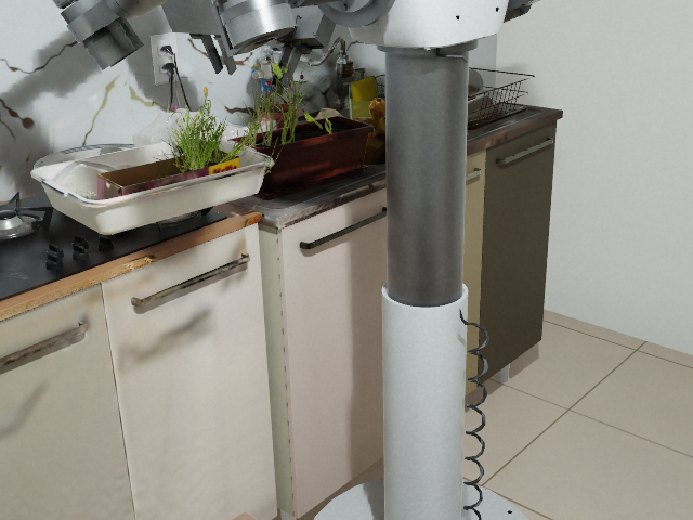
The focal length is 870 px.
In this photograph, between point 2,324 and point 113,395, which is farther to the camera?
point 113,395

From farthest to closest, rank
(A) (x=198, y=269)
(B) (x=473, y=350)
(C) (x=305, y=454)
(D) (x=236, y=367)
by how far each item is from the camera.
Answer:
1. (C) (x=305, y=454)
2. (D) (x=236, y=367)
3. (A) (x=198, y=269)
4. (B) (x=473, y=350)

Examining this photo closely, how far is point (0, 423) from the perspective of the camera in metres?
1.47

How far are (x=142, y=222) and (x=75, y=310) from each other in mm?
197

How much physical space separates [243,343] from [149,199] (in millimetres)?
440

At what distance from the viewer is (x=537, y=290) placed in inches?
109.92

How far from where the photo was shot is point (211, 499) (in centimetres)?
191.6

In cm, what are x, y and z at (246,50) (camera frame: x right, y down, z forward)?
(-13.3, -27.8, 115.4)

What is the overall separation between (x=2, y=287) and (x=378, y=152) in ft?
3.29

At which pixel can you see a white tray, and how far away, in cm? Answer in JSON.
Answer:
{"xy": [178, 200], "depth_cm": 161.5}

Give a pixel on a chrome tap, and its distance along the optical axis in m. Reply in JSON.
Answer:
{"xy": [347, 68], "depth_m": 2.279}

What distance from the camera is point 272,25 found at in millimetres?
1085

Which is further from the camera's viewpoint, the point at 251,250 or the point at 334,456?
the point at 334,456

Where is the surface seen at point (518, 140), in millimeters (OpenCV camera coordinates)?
(486, -339, 2468)

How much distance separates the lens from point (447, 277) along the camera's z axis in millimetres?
1538

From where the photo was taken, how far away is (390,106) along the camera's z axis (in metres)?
1.45

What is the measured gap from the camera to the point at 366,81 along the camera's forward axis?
2486 mm

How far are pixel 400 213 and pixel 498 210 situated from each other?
1036 mm

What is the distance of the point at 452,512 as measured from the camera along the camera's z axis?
1738mm
